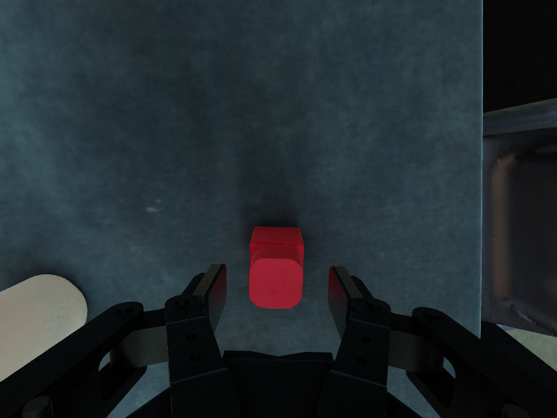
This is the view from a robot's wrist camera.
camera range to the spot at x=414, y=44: 18.3 centimetres
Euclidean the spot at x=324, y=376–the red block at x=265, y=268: 8.0 centimetres
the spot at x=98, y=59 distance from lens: 18.5 centimetres
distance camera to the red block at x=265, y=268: 15.0 centimetres
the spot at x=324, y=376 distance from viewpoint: 7.3 centimetres
